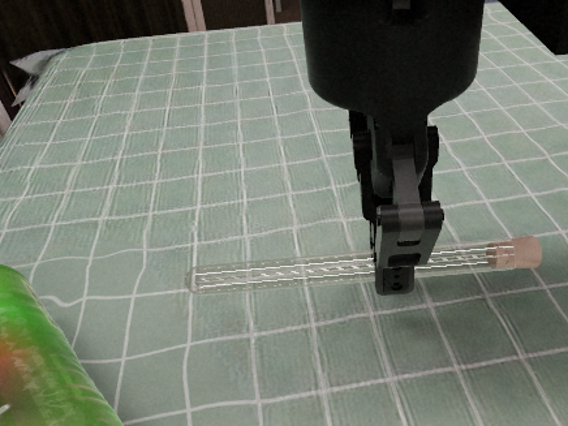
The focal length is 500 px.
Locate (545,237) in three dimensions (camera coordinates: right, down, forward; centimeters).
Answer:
(19.1, 1.8, 35.3)

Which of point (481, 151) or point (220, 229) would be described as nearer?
point (220, 229)

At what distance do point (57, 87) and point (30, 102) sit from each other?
3.8cm

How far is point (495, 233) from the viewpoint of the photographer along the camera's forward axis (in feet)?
1.19

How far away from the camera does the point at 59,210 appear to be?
44.0cm

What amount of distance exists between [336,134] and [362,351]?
0.25 meters

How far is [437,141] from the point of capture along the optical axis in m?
0.22

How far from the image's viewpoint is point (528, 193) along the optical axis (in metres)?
0.40

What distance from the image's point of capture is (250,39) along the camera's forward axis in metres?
0.72

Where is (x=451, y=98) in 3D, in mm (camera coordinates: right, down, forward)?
(68, -46, 199)

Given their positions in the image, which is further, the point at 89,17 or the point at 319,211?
the point at 89,17

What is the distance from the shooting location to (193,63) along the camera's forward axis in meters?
0.67

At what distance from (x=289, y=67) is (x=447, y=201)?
1.049ft

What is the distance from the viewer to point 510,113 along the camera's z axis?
49.4cm

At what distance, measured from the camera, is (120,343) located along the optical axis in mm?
322

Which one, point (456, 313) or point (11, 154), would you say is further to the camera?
point (11, 154)

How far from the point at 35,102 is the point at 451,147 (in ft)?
1.58
